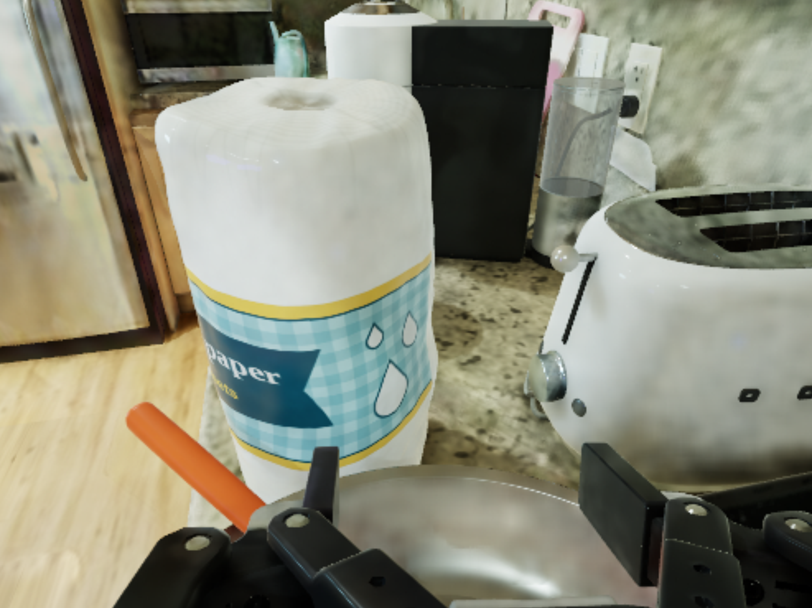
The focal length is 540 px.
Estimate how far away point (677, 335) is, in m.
0.341
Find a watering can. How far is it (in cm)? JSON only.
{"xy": [294, 55], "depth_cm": 176.4}
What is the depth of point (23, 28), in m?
1.439
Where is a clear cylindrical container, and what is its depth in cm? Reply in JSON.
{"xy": [580, 149], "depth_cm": 64.6}
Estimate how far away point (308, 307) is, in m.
0.282
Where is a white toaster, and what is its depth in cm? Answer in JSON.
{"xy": [728, 378], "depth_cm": 34.5}
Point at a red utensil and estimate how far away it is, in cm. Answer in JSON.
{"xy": [175, 447], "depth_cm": 27.4}
